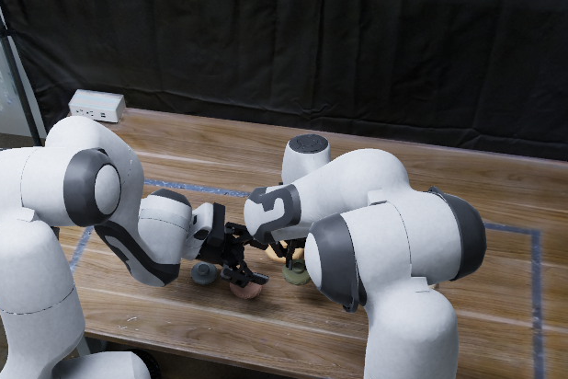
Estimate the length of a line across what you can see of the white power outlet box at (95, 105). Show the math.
True size ≈ 14.8 cm
Edge pixels: (70, 102), (123, 109)
Size in the image = √((123 - 70)² + (109 - 102)²) = 53 px
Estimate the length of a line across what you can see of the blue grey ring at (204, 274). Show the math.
True size ≈ 6.1 cm
Edge pixels: (191, 270), (216, 277)
Size in the image = √((216 - 191)² + (277 - 270)²) = 26 px
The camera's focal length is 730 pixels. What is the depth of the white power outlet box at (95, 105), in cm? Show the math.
Distance from the camera = focal length × true size / size in the image = 730 × 14.8 / 53 = 203.8 cm
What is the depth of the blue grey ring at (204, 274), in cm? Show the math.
Distance from the camera = focal length × true size / size in the image = 730 × 6.1 / 26 = 171.3 cm
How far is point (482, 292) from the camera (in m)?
1.59
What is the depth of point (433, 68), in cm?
169.3
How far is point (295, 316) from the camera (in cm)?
158.1
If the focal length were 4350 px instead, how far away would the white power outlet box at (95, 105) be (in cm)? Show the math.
Distance from the camera = focal length × true size / size in the image = 4350 × 14.8 / 53 = 1214.7 cm
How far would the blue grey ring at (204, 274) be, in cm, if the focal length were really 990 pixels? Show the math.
Distance from the camera = focal length × true size / size in the image = 990 × 6.1 / 26 = 232.3 cm
